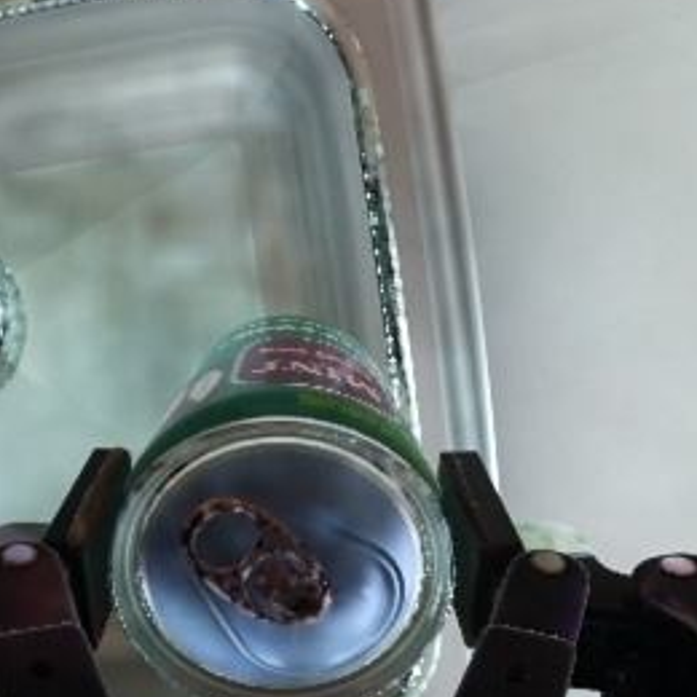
**What's the depth of the green soda can at (290, 516) in this frame?**
4.4 inches

**Does the surface at (188, 314) sit beyond the 9 inches mark from the camera? True or false?**
true

**What is the true 3D distance from the surface at (432, 14) to the green soda can at (290, 516)?**
7.6 inches

